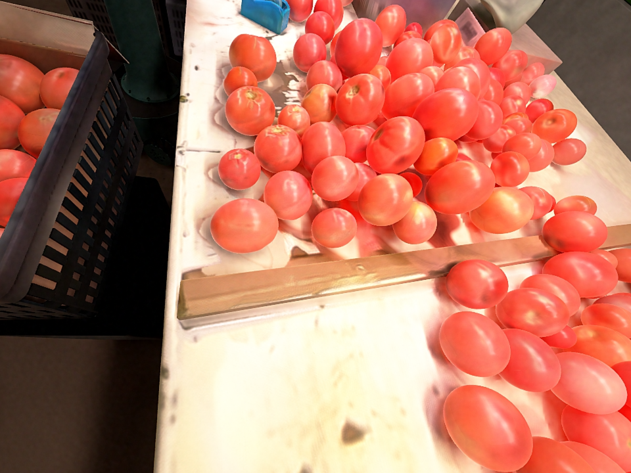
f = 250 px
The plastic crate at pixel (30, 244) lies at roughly 26.9 cm from the camera.
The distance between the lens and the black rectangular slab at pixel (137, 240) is 50.8 cm.
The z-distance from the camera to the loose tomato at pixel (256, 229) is 30.1 cm.
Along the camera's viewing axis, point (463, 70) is 46.2 cm out.
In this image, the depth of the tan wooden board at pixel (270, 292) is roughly 31.8 cm.
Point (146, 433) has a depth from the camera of 79.5 cm.
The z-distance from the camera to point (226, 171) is 34.5 cm.
